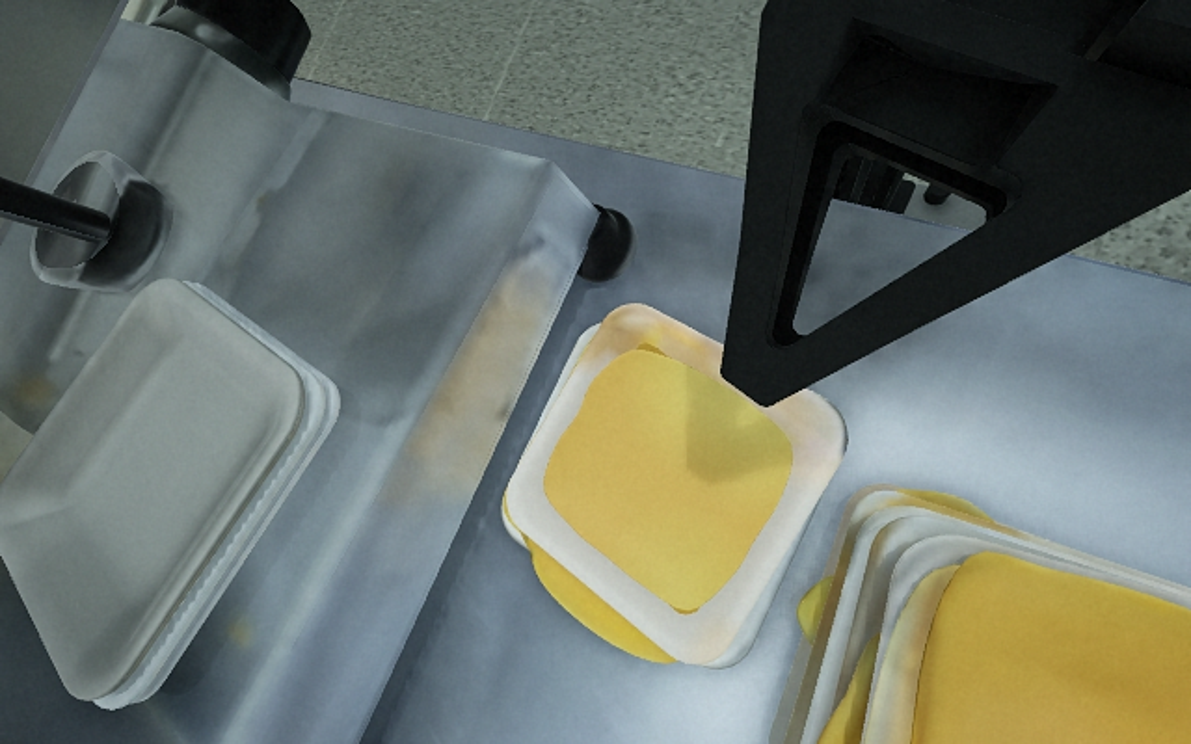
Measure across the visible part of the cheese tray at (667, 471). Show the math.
Actual size ≈ 12.3 cm
Edges: (551, 409), (787, 551)
Size in pixels = √((787 - 551)² + (551 - 409)²) = 275 px
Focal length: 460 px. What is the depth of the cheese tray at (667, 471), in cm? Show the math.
Distance = focal length × actual size / size in pixels = 460 × 12.3 / 275 = 20.6 cm
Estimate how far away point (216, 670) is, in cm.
17.8
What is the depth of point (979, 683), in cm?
12.7
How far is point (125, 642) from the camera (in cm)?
15.9
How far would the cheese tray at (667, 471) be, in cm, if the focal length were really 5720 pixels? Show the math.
Distance = focal length × actual size / size in pixels = 5720 × 12.3 / 275 = 255.8 cm
